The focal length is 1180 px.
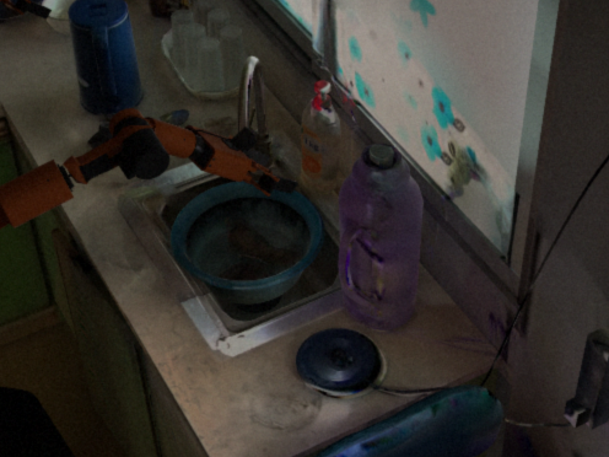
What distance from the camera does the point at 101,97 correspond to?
275.2 cm

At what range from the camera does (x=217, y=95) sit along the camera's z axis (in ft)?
9.185

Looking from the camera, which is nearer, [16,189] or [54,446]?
[16,189]

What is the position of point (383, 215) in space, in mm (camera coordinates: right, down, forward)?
(140, -23, 2080)

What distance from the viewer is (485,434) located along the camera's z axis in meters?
2.085

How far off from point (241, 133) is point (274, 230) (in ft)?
2.633

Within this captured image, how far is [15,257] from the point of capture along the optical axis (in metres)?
3.142

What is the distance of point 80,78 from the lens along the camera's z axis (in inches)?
108.38

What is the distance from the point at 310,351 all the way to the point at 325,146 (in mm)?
471

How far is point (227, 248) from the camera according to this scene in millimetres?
2574

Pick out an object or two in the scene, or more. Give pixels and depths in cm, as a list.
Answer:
- purple thermos flask (373, 205): 208.0 cm
- dark blue round lid (325, 355): 222.4 cm
- blue plastic basin (197, 216): 256.0 cm
- tall blue jug (103, 87): 266.7 cm

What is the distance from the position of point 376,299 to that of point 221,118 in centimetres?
71.5

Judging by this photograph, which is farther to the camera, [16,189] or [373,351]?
[373,351]

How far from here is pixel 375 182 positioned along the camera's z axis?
2066mm

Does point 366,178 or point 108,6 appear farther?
point 108,6

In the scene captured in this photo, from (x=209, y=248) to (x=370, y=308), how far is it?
1.603 feet

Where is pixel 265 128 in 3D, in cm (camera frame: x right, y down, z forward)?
(-8.4, -21.8, 257.1)

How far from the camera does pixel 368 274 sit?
2.179 metres
